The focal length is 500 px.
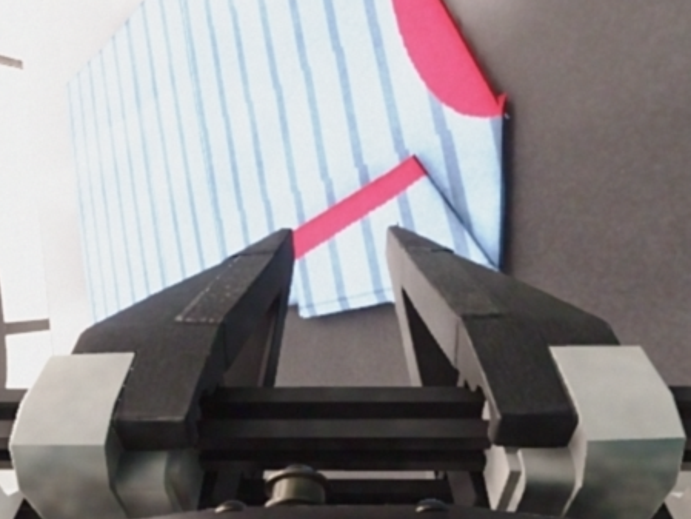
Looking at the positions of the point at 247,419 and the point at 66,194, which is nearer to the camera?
the point at 247,419

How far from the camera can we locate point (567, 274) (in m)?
0.223

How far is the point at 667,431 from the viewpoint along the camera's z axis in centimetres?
6.8

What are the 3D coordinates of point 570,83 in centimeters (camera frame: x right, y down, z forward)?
(9.6, -7.5, 22.1)

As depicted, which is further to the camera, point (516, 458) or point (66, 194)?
point (66, 194)

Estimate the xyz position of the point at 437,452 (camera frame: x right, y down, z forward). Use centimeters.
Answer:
(1.5, 3.2, 8.4)

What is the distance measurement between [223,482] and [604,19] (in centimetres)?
22.6

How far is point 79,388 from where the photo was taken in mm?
73

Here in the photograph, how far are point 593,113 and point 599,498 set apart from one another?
0.609ft

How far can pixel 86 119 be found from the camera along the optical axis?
0.496m

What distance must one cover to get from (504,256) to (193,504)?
193mm

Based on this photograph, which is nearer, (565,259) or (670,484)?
(670,484)

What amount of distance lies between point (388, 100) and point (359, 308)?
117 millimetres

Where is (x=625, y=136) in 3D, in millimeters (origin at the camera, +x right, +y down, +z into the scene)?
(113, -50, 208)

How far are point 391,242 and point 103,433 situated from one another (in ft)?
0.313

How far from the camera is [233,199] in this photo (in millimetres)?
355

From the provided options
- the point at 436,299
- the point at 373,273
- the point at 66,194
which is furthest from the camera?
the point at 66,194

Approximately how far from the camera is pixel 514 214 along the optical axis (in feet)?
0.776

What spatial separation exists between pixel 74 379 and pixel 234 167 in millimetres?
294

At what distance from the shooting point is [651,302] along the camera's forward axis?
203 millimetres

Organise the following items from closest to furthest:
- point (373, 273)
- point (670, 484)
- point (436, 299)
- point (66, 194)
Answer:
point (670, 484) < point (436, 299) < point (373, 273) < point (66, 194)

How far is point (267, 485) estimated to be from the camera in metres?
0.069

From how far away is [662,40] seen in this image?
0.656 feet
